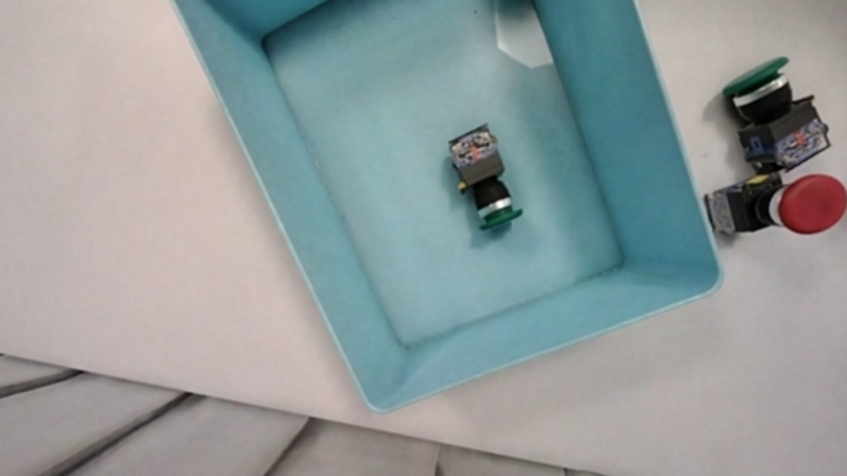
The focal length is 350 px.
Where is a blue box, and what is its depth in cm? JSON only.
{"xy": [313, 24], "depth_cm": 29.1}
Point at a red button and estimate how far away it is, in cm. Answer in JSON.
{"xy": [788, 205], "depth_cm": 21.9}
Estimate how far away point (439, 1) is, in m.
0.282
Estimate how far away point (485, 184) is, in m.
0.276
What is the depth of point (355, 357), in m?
0.242
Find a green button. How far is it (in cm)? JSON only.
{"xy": [793, 123], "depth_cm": 25.2}
